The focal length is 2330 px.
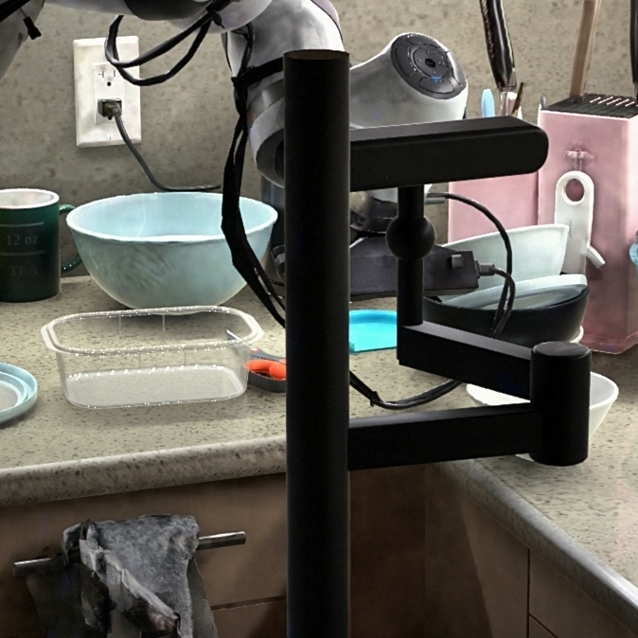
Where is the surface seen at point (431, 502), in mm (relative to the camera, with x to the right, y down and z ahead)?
(102, 167, 2122)

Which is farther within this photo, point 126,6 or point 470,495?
point 470,495

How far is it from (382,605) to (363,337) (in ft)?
1.00

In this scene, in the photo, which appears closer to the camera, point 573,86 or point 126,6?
point 126,6

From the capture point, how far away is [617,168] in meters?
2.25

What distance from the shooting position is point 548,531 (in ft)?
5.99

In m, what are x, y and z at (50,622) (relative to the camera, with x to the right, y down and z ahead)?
(-0.232, 0.262, 2.016)

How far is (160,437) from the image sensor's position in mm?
2037

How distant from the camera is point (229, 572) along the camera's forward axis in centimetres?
208.6

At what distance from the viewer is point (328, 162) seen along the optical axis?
48.22 inches

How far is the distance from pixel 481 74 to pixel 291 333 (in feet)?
4.79

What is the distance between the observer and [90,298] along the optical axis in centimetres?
248.2

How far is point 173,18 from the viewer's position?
155.1 centimetres

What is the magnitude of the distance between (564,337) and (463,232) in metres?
0.21

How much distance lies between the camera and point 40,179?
252.9cm

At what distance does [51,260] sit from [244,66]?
61.5cm
